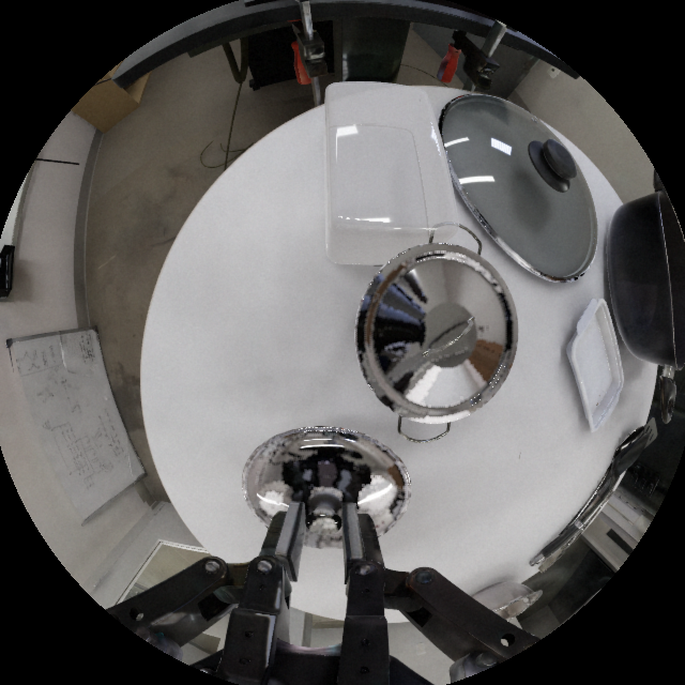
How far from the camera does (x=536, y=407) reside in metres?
0.201

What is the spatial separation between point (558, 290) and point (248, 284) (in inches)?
12.03

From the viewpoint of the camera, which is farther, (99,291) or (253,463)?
(99,291)

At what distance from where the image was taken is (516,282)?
0.187 m

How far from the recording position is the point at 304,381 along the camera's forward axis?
0.194 meters

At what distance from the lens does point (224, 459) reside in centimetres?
20.2

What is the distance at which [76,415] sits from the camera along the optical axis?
0.655 metres

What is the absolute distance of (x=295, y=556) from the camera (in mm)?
70

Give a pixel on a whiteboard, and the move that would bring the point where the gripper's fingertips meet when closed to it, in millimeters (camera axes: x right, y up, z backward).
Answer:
(86, 435), offset (-1265, -374, -578)

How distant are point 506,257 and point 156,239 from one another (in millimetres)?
1283

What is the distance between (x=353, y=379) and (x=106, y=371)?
4.931ft

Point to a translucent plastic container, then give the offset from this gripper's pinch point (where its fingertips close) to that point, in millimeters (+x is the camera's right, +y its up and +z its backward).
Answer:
[405, 149], offset (47, 204, -12)

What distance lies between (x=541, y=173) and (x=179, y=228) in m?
1.211

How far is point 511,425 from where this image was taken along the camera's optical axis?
0.664ft

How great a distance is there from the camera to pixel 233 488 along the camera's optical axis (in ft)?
0.677

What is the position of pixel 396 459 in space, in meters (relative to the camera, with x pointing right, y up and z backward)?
(0.027, -0.058, -0.110)

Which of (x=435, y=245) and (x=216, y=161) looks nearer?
(x=435, y=245)

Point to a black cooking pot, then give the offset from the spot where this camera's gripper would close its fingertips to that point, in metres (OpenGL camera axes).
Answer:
(612, 272), offset (0.353, 0.175, -0.064)

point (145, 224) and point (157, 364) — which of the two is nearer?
point (157, 364)

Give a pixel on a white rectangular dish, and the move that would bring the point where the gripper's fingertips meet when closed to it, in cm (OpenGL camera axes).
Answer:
(599, 387), offset (35.8, 2.4, -9.6)

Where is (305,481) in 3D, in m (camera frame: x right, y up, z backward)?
(-0.017, -0.065, -0.102)
